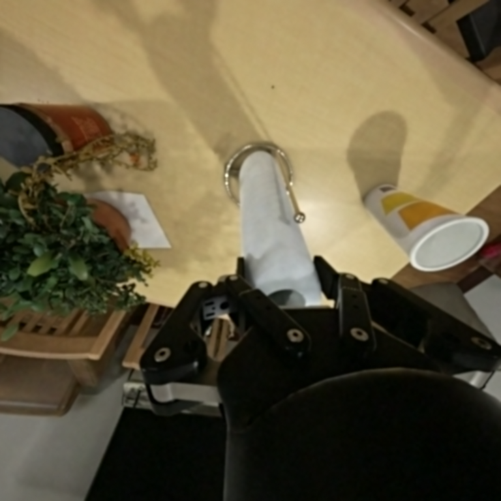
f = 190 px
> Suppose you drive the end effector forward by 2 centimetres. Would you still come up short of the potted green plant at (38, 251)? Reply YES or NO.
YES.
> how far in front of the tool tip is the jar at (84, 128), along the approach
No need to be exact. Don't use digits.
Seventeen centimetres.
> How far should the end effector advance along its axis to be level with the white cup at (424, 235)? No need to be exact. Don't use digits.
Eight centimetres.
> Moving forward 40 centimetres along where it's aimed, does the hand stay short of the white paper sheet at (156, 237)? Reply YES or NO.
NO.
> How far to the side of the end effector does the white cup at (424, 235) lie? No need to be exact. Don't use digits.
Right: twenty-one centimetres.
> Compute the x-y correction (end-effector frame, no approach) needed to point the gripper at the jar at (84, 128). No need to be exact. Don't use digits.
Left: twenty-six centimetres and up: fourteen centimetres.
